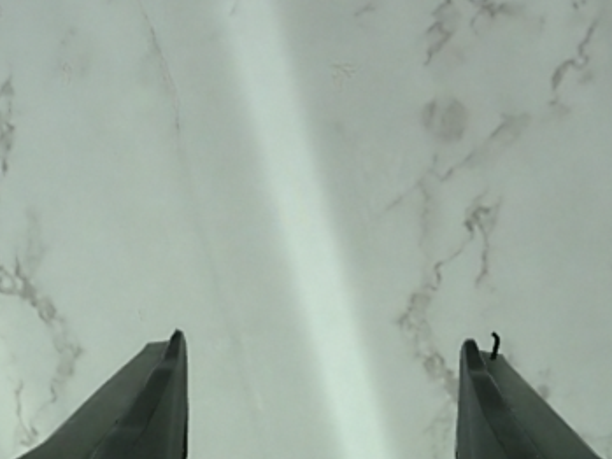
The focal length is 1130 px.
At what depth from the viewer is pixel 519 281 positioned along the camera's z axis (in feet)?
1.08

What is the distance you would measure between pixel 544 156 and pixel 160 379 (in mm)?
209

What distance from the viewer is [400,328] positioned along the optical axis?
1.126ft

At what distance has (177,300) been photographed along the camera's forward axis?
0.36 meters

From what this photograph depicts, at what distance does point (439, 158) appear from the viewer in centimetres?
32.3

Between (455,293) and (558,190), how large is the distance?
1.73 inches

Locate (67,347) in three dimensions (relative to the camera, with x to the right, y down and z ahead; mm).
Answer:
(-79, 39, 374)

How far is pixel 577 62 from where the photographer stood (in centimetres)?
30.5

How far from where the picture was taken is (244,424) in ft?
1.21

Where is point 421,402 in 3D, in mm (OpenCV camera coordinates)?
(35, 53, 350)

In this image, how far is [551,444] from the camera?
108 mm

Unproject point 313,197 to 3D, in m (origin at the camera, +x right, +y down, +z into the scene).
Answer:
(0.002, -0.010, 0.336)

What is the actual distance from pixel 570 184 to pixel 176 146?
116 mm

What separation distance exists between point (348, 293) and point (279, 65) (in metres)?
0.07

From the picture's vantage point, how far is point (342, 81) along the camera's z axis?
0.32 meters

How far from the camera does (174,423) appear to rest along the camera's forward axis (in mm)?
140
